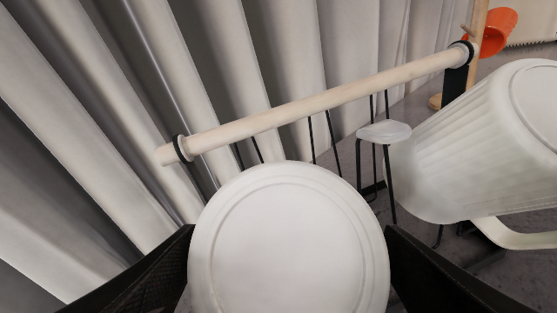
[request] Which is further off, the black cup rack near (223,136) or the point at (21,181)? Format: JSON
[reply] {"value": "point at (21,181)"}
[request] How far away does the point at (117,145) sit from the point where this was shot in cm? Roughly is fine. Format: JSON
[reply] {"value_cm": 25}
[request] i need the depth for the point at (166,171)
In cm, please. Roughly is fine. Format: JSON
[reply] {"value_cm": 25}
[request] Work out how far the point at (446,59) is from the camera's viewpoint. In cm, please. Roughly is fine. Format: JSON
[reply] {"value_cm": 15}
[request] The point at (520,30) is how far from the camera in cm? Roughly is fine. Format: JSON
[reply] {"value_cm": 68}
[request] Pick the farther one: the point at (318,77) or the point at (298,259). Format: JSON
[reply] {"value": "point at (318,77)"}
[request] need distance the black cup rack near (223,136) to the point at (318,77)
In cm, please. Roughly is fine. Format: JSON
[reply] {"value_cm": 27}
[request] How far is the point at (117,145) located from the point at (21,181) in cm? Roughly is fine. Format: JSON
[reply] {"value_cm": 8}
